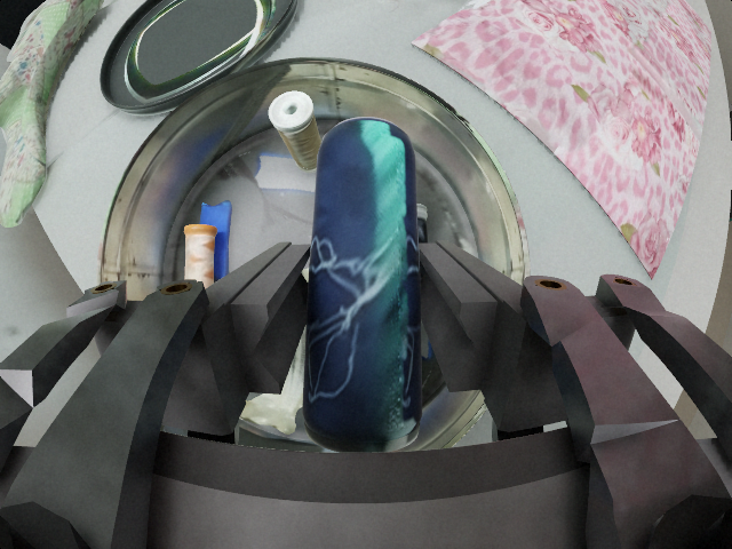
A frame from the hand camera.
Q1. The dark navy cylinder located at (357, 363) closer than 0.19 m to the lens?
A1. Yes.

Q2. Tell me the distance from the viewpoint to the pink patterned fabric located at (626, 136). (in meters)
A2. 0.18 m.

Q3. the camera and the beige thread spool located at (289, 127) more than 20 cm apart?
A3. No.

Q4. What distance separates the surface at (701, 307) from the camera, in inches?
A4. 7 in.

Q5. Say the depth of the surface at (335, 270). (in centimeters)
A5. 9 cm.

